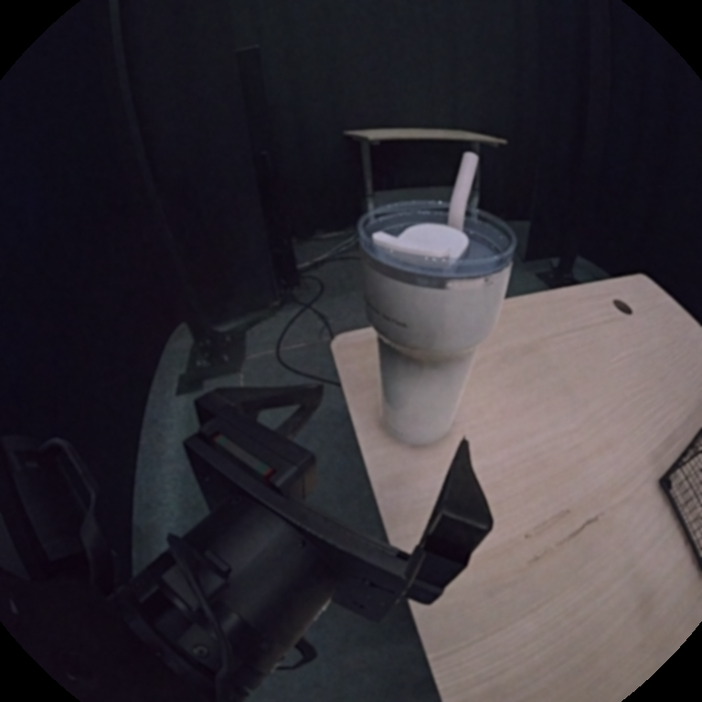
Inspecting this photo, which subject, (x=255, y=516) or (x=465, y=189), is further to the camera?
(x=465, y=189)

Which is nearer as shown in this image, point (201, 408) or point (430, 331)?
point (201, 408)

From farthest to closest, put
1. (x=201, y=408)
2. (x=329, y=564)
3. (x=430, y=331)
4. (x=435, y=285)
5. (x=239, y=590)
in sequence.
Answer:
1. (x=430, y=331)
2. (x=435, y=285)
3. (x=201, y=408)
4. (x=329, y=564)
5. (x=239, y=590)

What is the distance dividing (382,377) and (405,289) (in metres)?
0.106

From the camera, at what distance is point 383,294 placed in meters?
0.172

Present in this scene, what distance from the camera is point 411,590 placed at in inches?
4.03

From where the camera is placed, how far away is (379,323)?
19.0cm

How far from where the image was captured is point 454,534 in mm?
90

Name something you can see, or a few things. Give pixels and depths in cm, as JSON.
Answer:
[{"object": "drinking straw", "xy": [466, 176], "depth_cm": 17.7}, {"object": "tumbler", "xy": [428, 378], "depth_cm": 21.2}, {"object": "black wire basket", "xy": [664, 483], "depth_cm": 18.9}]

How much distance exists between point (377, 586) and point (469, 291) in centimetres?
14.0

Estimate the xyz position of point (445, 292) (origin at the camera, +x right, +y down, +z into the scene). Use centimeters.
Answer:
(4.9, -3.0, 15.1)

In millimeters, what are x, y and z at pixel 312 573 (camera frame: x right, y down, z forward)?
(-12, 71, 79)

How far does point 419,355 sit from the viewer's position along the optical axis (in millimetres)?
193

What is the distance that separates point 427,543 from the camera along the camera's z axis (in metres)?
0.099

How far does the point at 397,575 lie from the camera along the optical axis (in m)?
0.069

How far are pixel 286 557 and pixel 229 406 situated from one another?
2.84 inches

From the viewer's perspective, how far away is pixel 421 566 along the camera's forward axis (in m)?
0.096

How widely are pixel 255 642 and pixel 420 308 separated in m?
0.163
